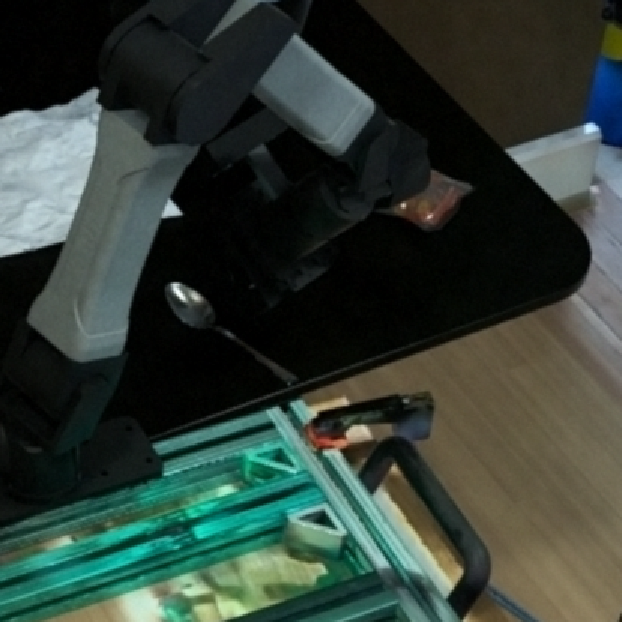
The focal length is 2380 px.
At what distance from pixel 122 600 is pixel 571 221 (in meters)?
0.72

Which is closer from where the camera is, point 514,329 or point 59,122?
point 59,122

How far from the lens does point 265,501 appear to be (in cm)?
196.7

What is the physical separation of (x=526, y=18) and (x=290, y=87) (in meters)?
1.52

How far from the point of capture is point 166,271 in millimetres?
2292

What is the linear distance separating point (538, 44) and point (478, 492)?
2.191ft

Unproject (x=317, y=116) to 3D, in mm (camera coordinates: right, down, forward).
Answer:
(5, -155, 1895)

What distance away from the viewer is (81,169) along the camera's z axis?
238.6 cm

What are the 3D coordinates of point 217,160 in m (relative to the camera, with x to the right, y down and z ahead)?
(-0.080, -0.129, 2.037)

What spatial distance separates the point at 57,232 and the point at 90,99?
0.20 m

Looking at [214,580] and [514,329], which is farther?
[514,329]

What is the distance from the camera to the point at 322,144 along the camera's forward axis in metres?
1.92

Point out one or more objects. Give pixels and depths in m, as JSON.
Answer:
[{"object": "silver metal spoon", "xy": [199, 316], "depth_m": 2.247}]

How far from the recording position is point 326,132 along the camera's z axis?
1.91 meters

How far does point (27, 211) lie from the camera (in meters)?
2.33

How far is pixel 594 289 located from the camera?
136.16 inches

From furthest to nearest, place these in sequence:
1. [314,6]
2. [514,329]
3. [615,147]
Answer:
[615,147] > [514,329] > [314,6]

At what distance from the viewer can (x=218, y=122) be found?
176.8 cm
